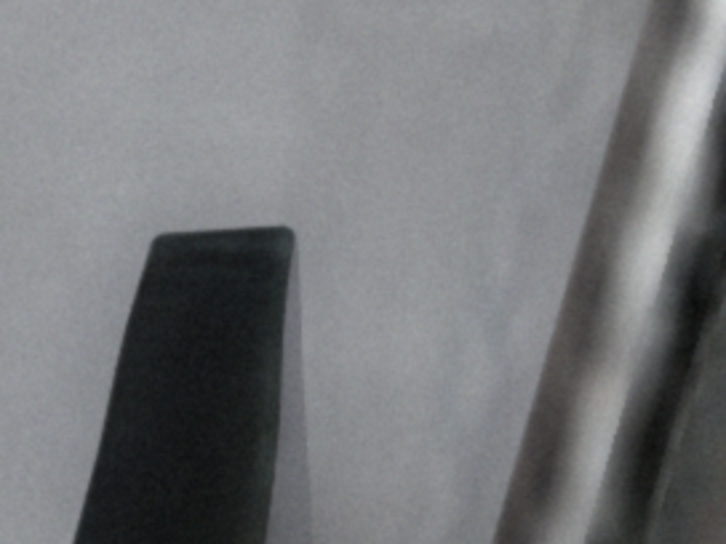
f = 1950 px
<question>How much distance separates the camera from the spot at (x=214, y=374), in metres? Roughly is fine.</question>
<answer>0.09 m</answer>
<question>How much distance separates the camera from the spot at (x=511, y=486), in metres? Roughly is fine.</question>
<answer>0.11 m</answer>
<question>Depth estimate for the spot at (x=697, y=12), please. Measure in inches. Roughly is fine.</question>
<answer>4 in</answer>
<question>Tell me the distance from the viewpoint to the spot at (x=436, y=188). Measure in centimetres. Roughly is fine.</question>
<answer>13 cm</answer>
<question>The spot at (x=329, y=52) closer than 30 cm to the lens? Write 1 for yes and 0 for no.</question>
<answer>1</answer>
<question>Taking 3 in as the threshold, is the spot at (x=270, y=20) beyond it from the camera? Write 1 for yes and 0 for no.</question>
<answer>1</answer>
